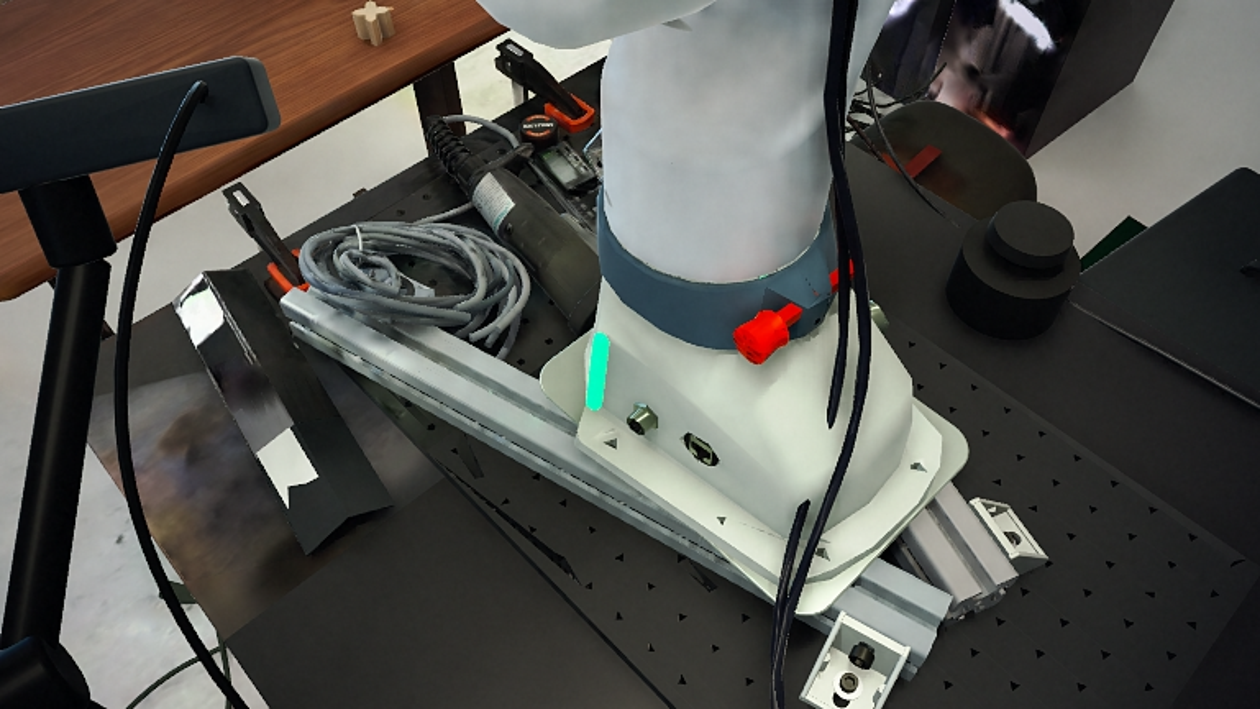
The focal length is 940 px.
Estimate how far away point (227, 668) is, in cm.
125.4
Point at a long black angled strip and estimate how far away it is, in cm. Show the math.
Location: (261, 358)
Edges: (236, 425), (317, 377)
Apparent span = √((317 - 236)² + (425 - 377)²) = 94 px
Actual span ≈ 6.0 cm
Depth = focal length × actual span / apparent span = 940 × 6.0 / 94 = 60.0 cm
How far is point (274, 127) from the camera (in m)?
0.39
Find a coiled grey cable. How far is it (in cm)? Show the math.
Location: (494, 263)
Edges: (311, 236), (524, 306)
Apparent span = √((524 - 311)² + (306 - 236)²) = 224 px
Actual span ≈ 14.8 cm
Depth = focal length × actual span / apparent span = 940 × 14.8 / 224 = 62.1 cm
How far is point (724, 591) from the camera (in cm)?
54.4
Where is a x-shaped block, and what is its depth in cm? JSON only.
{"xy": [366, 18], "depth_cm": 82.2}
